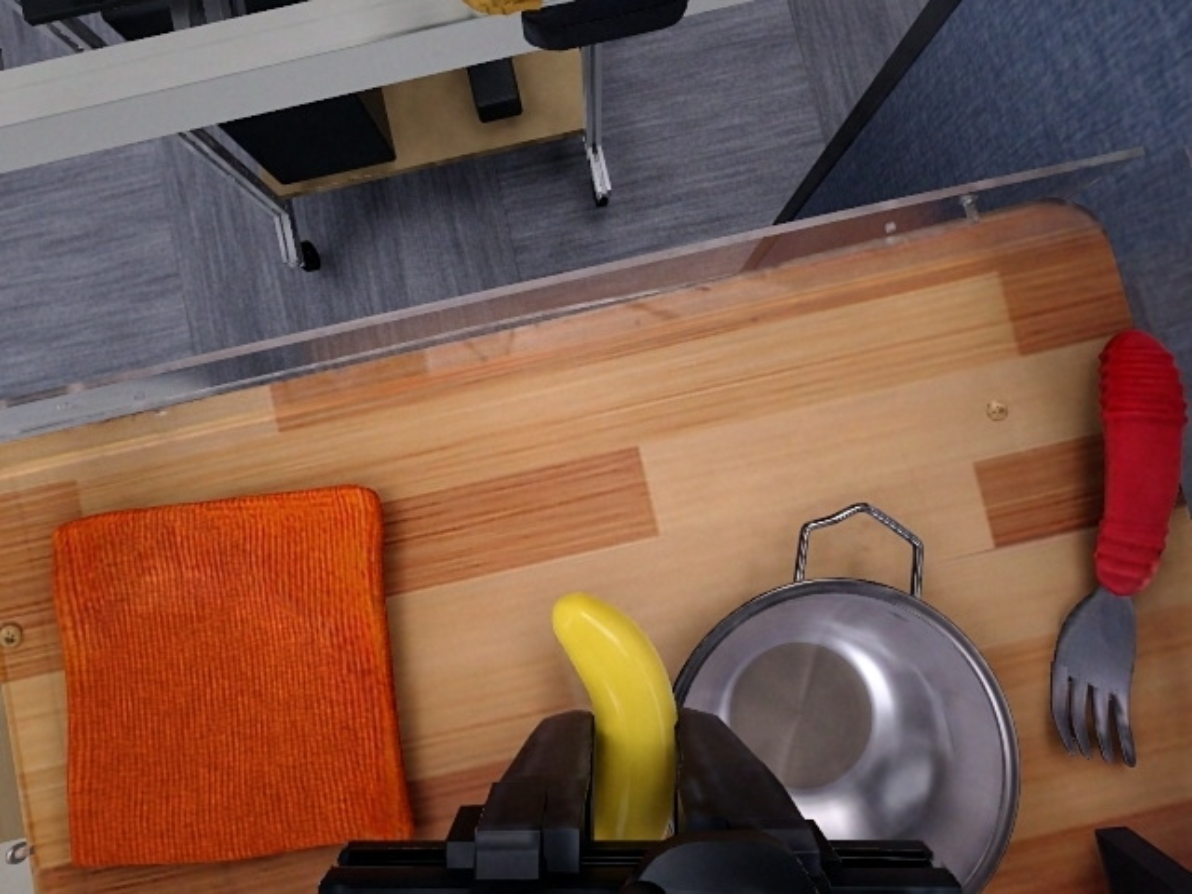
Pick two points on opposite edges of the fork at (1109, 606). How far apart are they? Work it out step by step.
Real span ≈ 13.5 cm
Opposite edges: (1087, 757), (1151, 337)
Span in the image = √((1151 - 1087)² + (757 - 337)²) = 425 px
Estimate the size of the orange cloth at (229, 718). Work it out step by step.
Real span ≈ 11.2 cm
Opposite edges: (208, 501), (244, 858)
Span in the image = √((244 - 208)² + (858 - 501)²) = 359 px
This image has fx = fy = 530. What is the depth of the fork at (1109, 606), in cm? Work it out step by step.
Distance from the camera = focal length × real span / span in the image = 530 × 13.5 / 425 = 16.8 cm
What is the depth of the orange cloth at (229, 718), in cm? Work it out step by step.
Distance from the camera = focal length × real span / span in the image = 530 × 11.2 / 359 = 16.5 cm
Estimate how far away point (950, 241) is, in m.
0.182
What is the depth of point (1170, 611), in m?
0.175
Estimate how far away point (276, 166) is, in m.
0.668
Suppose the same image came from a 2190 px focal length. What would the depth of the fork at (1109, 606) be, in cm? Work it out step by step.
Distance from the camera = focal length × real span / span in the image = 2190 × 13.5 / 425 = 69.6 cm
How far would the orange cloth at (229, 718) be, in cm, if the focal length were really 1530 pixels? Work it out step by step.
Distance from the camera = focal length × real span / span in the image = 1530 × 11.2 / 359 = 47.7 cm
